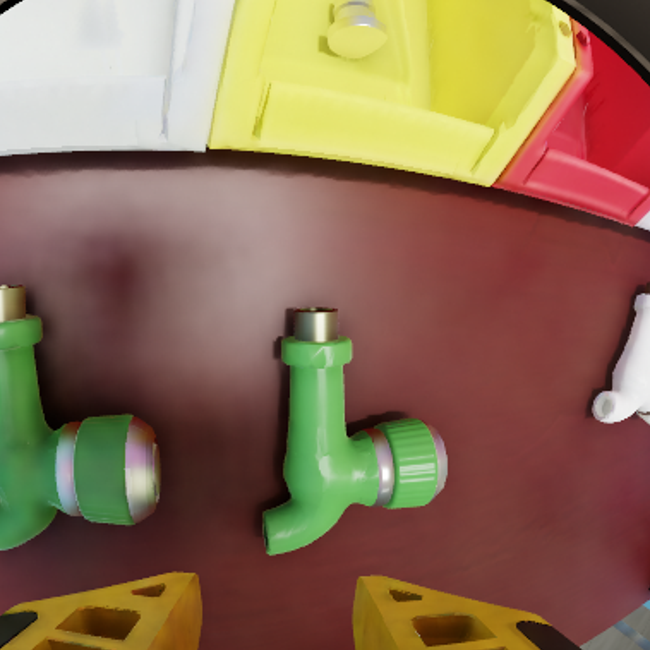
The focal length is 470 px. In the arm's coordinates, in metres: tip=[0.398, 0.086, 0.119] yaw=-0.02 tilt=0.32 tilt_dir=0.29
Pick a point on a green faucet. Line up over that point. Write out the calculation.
Green faucet: pixel (40, 475)
Going straight down, the gripper lands at: (200, 417)
Gap right in the image ≈ -0.065 m
Gap up in the image ≈ -0.007 m
Image right, in the arm's axes = (cos(yaw), sin(yaw)) = (cos(-0.02), sin(-0.02)) = (1.000, -0.020)
Image up, in the arm's axes = (-sin(yaw), cos(yaw)) = (0.020, 1.000)
Move = gap right × image right + gap up × image up = -0.065 × (1.000, -0.020) + (-0.007) × (0.020, 1.000) = (-0.065, -0.006) m
New position = tip + move = (0.398, 0.086) + (-0.065, -0.006) = (0.333, 0.080) m
Distance to move = √((-0.065)² + (-0.006)²) = 0.065 m
Already lined up (within 0.02 m)? 0.065 ≥ 0.02, so no
